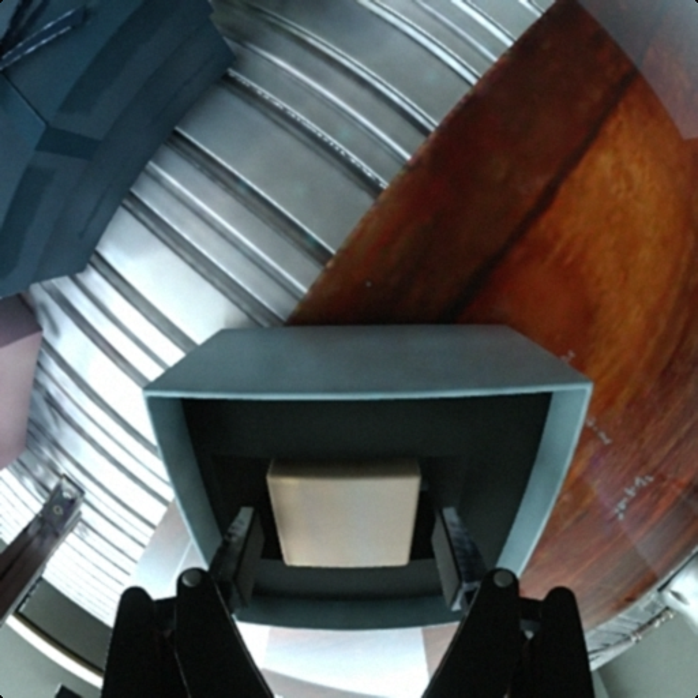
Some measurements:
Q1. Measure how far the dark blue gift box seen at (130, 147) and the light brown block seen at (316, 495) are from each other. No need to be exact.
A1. Approx. 0.17m.

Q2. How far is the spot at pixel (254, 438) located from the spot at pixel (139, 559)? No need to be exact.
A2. Approx. 0.25m.

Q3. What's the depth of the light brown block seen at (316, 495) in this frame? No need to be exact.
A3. Approx. 0.12m.

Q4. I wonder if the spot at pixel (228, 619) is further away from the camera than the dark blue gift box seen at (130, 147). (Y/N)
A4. N.

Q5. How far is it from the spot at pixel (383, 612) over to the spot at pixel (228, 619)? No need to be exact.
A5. Approx. 0.12m.

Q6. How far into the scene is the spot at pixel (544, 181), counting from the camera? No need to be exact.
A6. Approx. 0.14m.

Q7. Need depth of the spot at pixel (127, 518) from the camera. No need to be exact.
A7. Approx. 0.21m.

